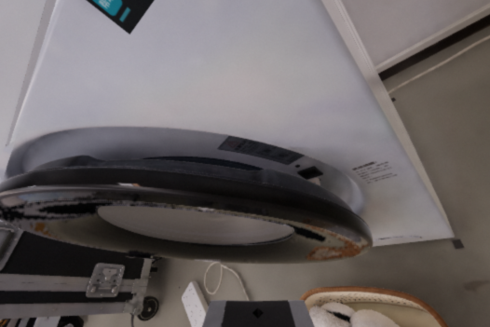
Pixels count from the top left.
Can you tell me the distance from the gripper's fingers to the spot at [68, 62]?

154 millimetres

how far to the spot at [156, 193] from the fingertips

98 millimetres

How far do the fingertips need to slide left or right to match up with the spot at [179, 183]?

Left: 49 millimetres

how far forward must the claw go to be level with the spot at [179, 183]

71 millimetres

